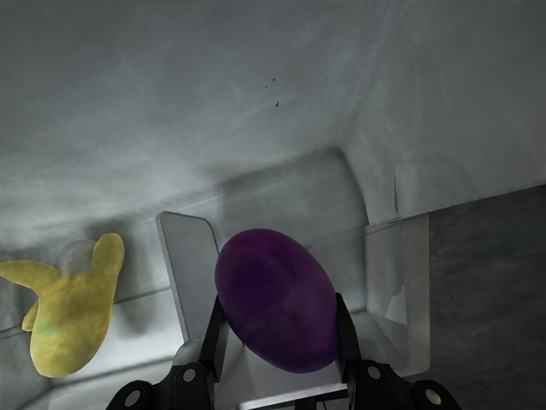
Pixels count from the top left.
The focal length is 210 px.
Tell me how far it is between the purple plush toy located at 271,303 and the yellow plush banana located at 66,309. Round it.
21 centimeters.

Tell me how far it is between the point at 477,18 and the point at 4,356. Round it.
44 centimeters.

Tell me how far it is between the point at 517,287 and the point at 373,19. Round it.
138 centimeters.

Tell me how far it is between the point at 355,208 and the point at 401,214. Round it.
9 centimeters.

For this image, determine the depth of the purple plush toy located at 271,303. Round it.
10 centimeters.

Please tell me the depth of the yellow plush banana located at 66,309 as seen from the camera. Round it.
18 centimeters.

